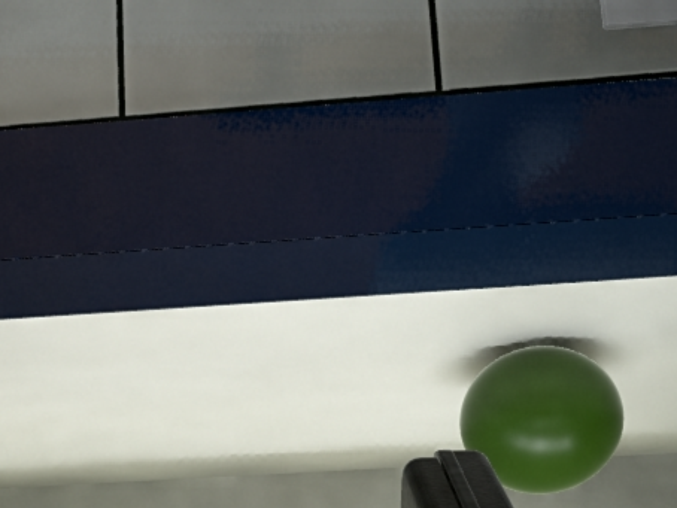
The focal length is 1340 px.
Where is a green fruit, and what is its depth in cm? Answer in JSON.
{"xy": [571, 422], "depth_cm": 50.0}
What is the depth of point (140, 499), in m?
0.781
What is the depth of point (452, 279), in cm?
46.0
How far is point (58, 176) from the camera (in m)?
0.484
